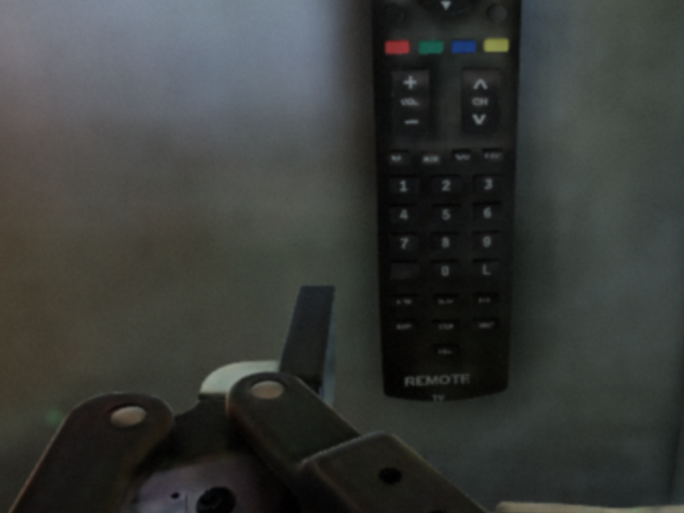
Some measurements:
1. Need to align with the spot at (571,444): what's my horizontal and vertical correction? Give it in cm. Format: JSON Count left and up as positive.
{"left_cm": -5.4, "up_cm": -13.3}
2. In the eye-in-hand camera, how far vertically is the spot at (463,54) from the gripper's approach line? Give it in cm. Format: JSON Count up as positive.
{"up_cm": 3.9}
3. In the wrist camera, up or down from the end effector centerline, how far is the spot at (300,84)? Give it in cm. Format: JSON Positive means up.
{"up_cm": 2.5}
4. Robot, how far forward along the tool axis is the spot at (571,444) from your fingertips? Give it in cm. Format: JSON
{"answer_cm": 14.6}
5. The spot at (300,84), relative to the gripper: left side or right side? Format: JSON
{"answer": "left"}
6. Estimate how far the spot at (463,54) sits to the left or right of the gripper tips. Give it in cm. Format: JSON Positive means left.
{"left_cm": 0.1}
